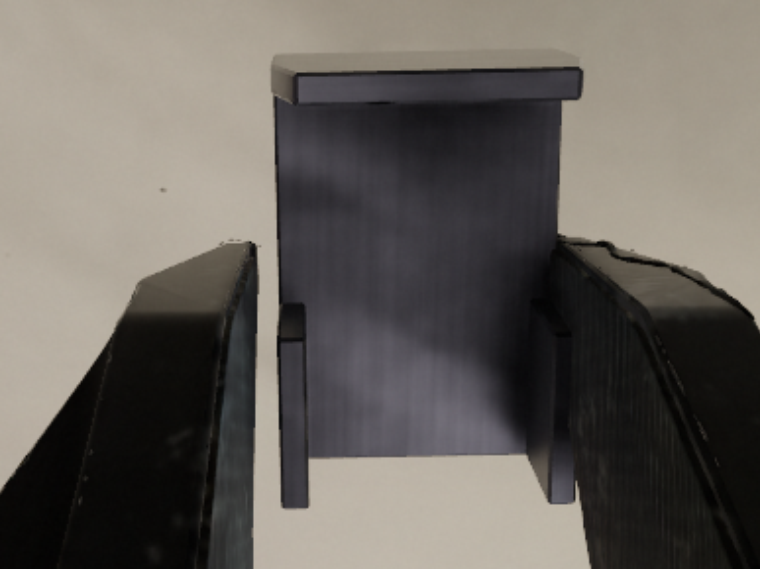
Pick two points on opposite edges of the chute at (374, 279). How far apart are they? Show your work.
Real size ~ 2.5 cm
Opposite edges: (279, 281), (549, 276)
Apparent size = sqrt((549 - 279)**2 + (281 - 276)**2) = 270 px
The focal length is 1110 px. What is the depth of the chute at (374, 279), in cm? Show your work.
Distance = focal length * real size / apparent size = 1110 * 2.5 / 270 = 10.3 cm
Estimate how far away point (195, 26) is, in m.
0.216
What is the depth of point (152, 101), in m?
0.228
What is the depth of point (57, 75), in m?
0.229
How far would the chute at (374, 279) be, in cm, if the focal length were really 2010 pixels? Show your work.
Distance = focal length * real size / apparent size = 2010 * 2.5 / 270 = 18.6 cm
